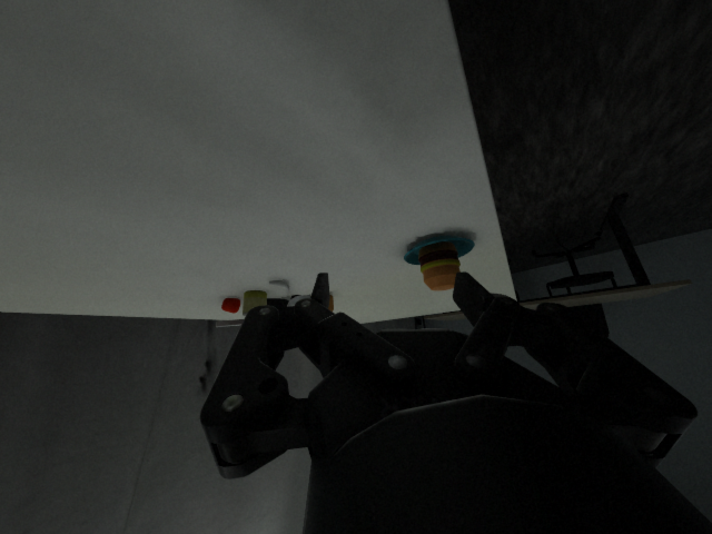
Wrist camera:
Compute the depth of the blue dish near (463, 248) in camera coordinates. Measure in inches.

about 14 inches

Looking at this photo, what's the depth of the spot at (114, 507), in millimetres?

about 1041 millimetres

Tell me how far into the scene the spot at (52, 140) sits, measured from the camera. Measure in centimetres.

about 14 centimetres

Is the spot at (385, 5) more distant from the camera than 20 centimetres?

nope

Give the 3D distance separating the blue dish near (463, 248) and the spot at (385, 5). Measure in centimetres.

about 30 centimetres

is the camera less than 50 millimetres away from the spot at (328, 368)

nope

